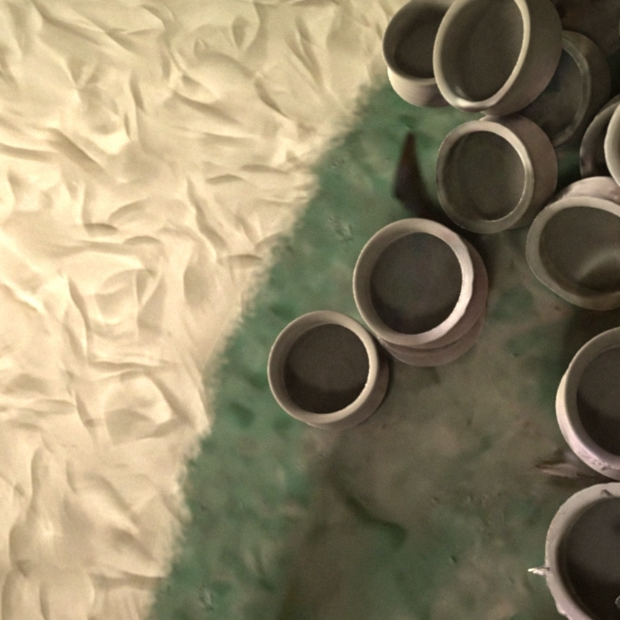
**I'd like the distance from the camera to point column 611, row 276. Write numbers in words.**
One thousand thirty-five millimetres.

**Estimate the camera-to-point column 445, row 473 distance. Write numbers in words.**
One thousand fifty-two millimetres.

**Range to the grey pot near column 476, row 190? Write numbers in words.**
One thousand one hundred forty-seven millimetres.

